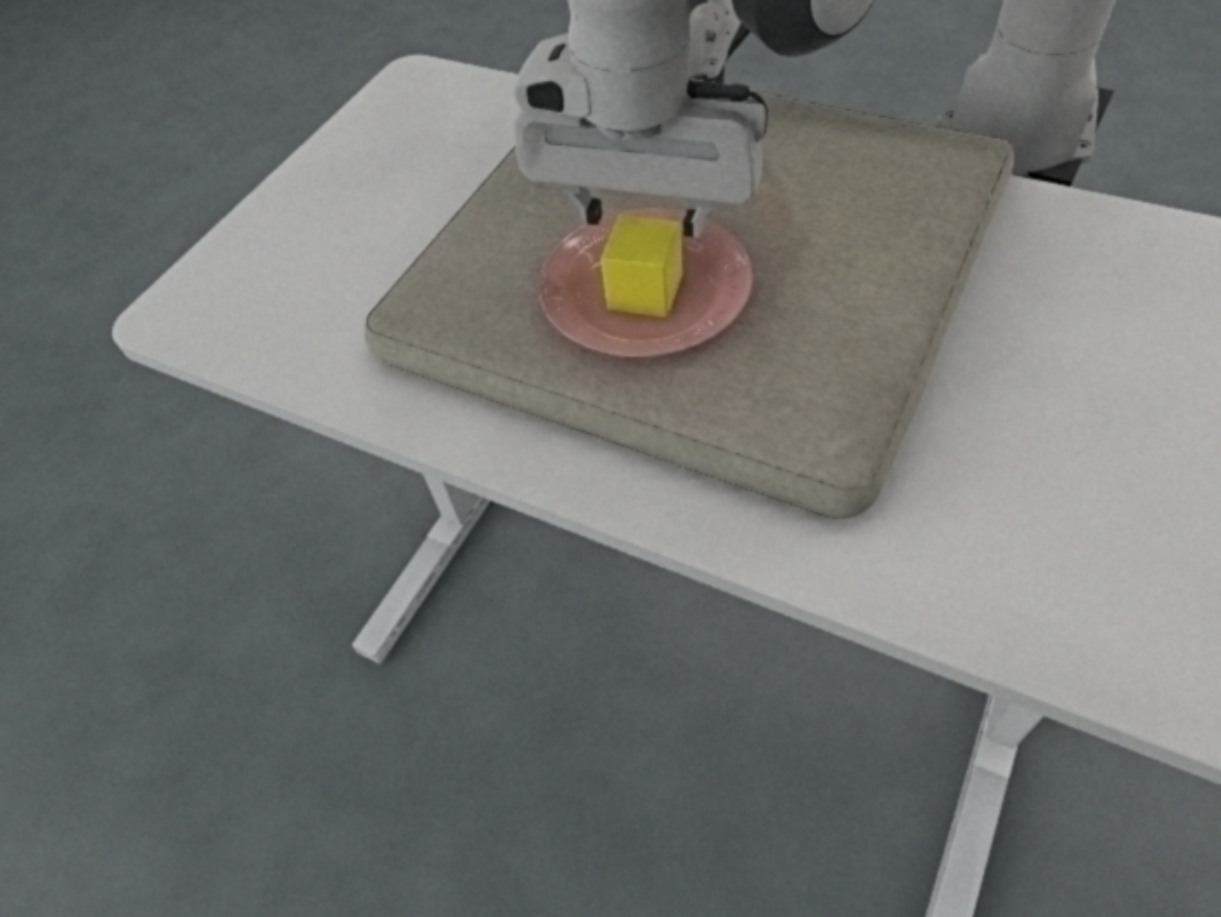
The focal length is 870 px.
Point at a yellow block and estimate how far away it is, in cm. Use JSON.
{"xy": [644, 289], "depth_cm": 78.7}
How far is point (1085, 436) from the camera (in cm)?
76.1
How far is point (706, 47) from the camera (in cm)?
122.9
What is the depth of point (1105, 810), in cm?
126.3
